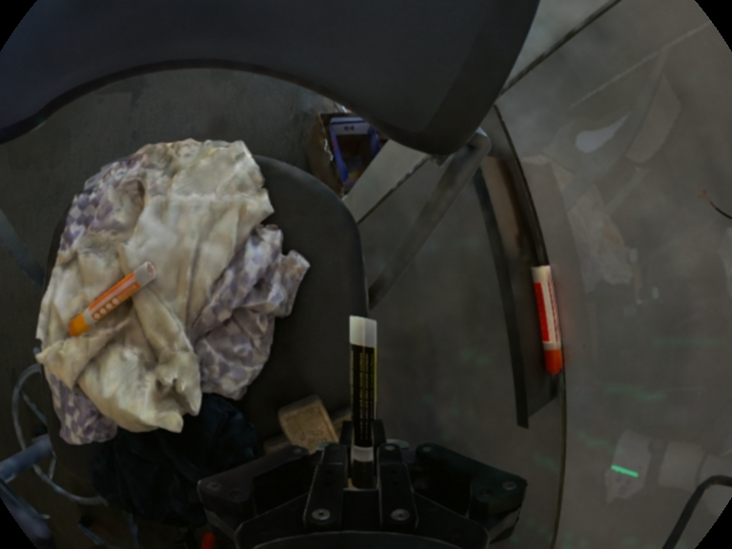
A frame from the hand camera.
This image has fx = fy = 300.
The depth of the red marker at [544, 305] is 0.29 metres.
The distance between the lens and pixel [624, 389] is 0.21 metres.
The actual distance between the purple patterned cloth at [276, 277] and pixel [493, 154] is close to 0.32 metres.
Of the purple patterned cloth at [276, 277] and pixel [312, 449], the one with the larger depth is the purple patterned cloth at [276, 277].
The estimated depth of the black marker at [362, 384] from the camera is 0.17 metres.
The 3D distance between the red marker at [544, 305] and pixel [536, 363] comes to 0.07 metres.
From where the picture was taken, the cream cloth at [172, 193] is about 0.28 metres away.
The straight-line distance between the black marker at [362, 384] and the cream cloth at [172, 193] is 0.30 metres.
